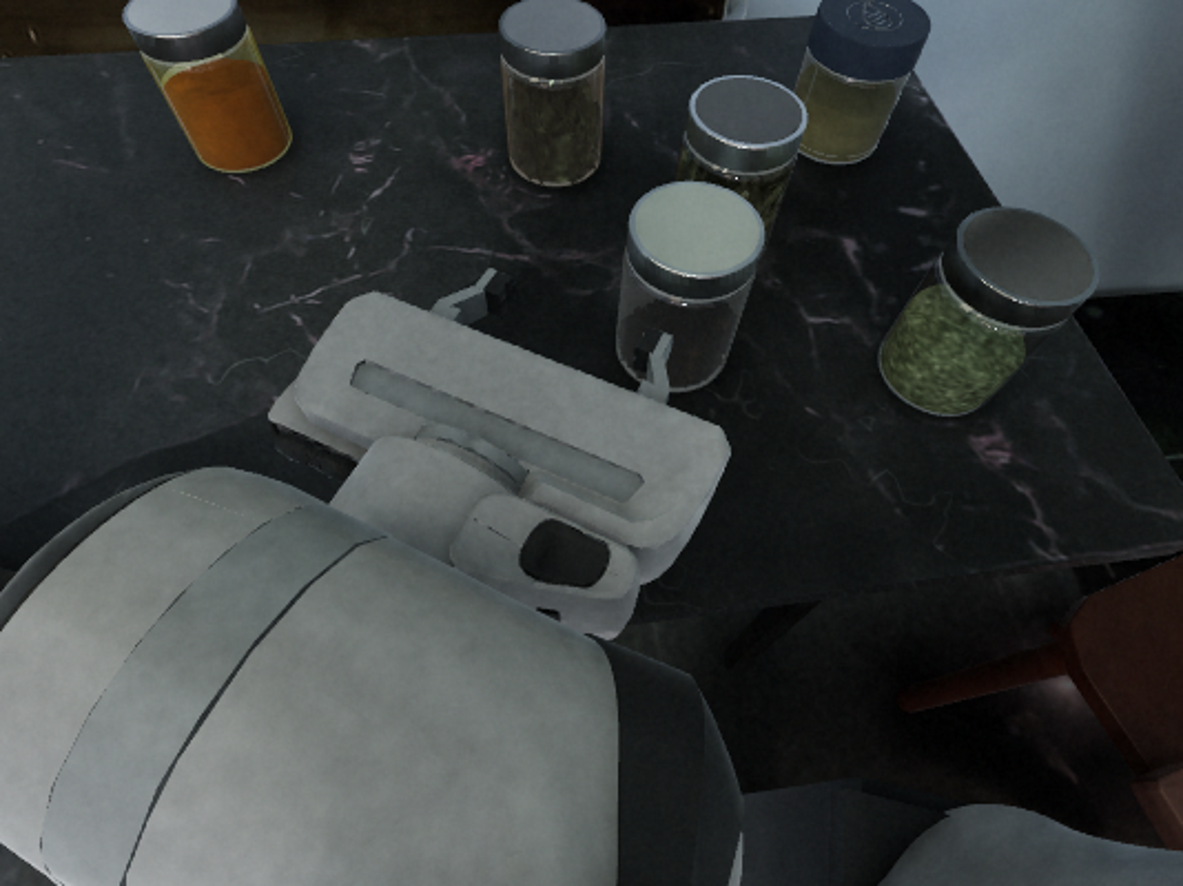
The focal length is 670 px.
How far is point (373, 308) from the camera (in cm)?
32.5
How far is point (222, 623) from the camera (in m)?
0.132
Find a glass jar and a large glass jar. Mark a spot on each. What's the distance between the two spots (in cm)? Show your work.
Glass jar: pixel (955, 373), depth ≈ 41.4 cm
Large glass jar: pixel (541, 127), depth ≈ 51.3 cm
Offset in the image plane ≈ 33.0 cm
Depth offset = 51.3 - 41.4 = 9.9 cm
Total distance = √(offset in the image plane² + depth offset²) = √(33.0² + 9.9²) = 34.5 cm
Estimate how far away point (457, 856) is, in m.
0.116
